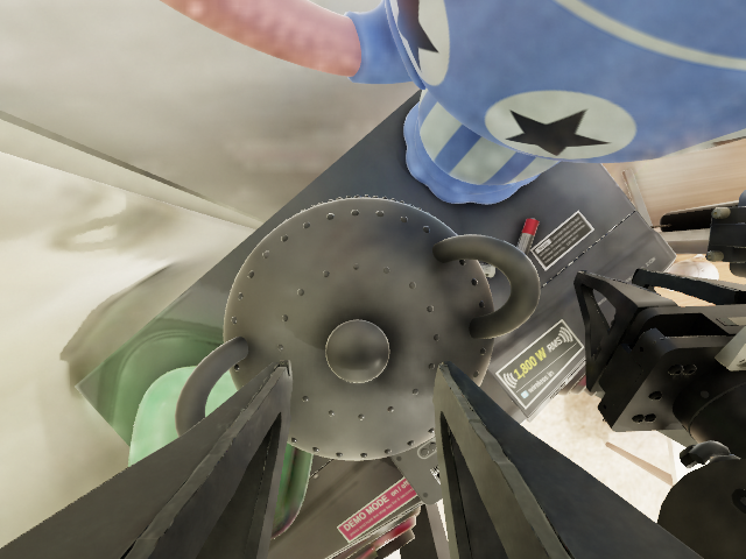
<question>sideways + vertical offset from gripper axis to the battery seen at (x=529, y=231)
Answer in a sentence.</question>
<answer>It's 13.0cm to the right and 2.4cm down.</answer>
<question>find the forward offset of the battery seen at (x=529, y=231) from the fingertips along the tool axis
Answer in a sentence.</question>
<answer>I'd say 18.1cm.</answer>
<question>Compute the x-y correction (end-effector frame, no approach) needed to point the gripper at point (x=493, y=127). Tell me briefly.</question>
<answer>Roughly 4.1cm to the right and 6.5cm up.</answer>
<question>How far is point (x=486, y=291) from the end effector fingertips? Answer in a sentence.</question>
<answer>That's about 7.2cm.</answer>
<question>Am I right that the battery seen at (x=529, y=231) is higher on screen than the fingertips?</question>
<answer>Yes.</answer>
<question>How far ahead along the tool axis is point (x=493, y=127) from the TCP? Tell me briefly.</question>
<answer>4.2cm or so.</answer>
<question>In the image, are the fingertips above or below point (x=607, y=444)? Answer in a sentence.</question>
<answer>In the image, the fingertips are above point (x=607, y=444).</answer>
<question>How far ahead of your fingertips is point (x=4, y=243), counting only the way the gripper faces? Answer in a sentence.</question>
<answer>I'd say 6.8cm.</answer>
